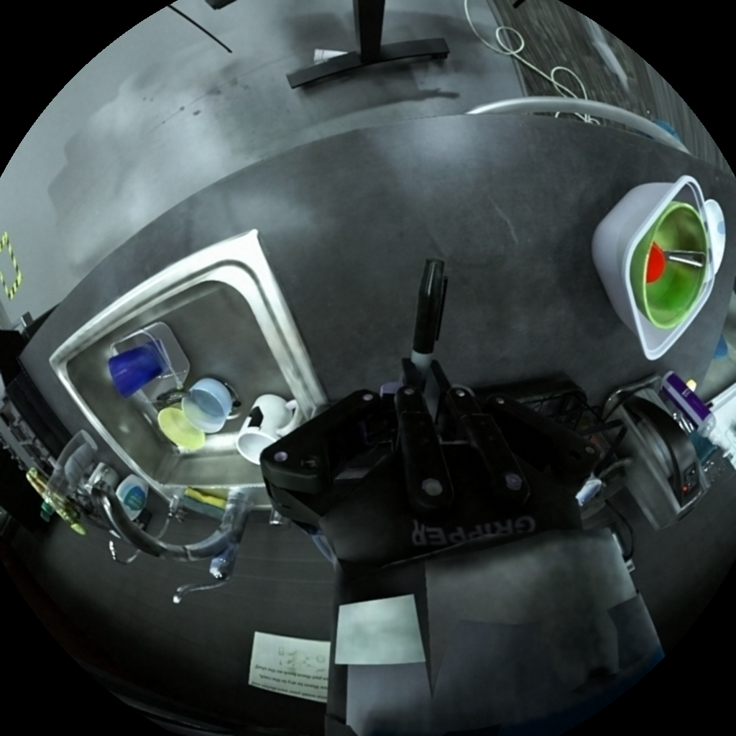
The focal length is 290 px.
the light grey plastic container at (612,243) depth from viewpoint (centimetres) = 18
the point at (141,459) depth (centimetres) = 49
the blue cup at (136,369) camera distance (centimetres) = 37
true distance the curved grey bar at (546,104) to the blue cup at (136,369) (centimetres) = 72
farther target (the curved grey bar at (546,104), the clear dish soap bottle at (80,456)) = clear dish soap bottle
the point at (146,131) camera depth (centimetres) = 66
the point at (436,481) vs the point at (106,430) farther = point at (106,430)
farther one between the point at (302,136) and the point at (623,445) = point at (302,136)
